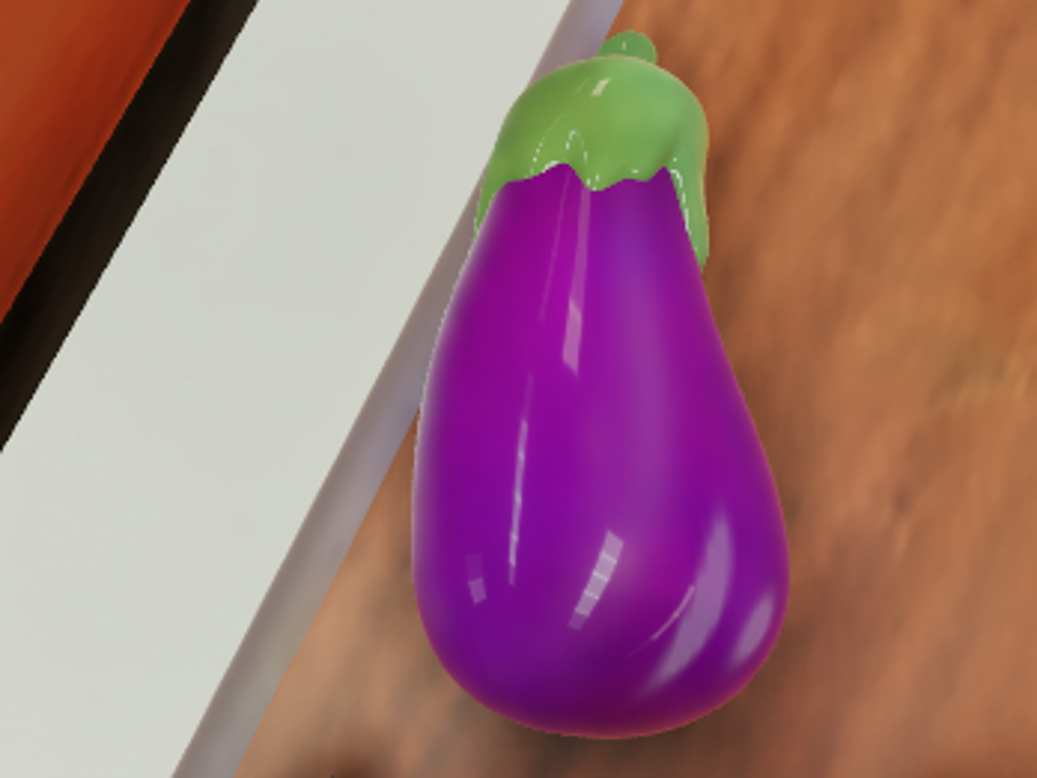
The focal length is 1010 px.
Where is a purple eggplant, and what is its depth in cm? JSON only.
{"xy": [630, 406], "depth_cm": 9.4}
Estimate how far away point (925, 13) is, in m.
0.125
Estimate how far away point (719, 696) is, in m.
0.099
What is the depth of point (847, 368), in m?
0.117
